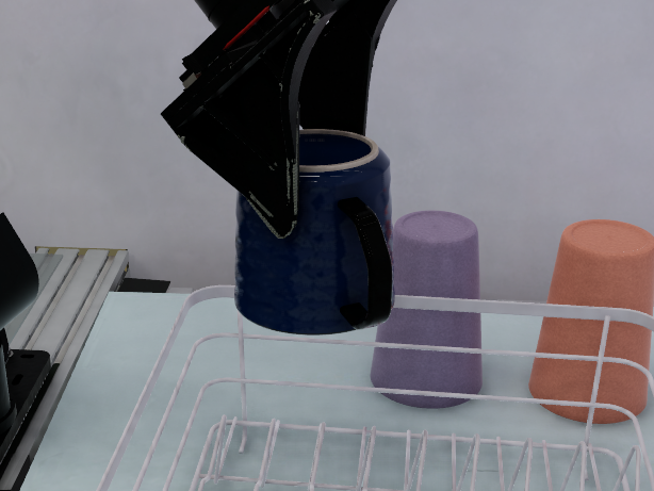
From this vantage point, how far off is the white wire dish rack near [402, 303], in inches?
~28.0 inches.

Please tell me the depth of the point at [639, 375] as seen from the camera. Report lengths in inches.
~30.9 inches.

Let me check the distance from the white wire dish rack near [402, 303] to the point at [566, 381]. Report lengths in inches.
~6.1 inches.

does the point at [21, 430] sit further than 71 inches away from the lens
No.

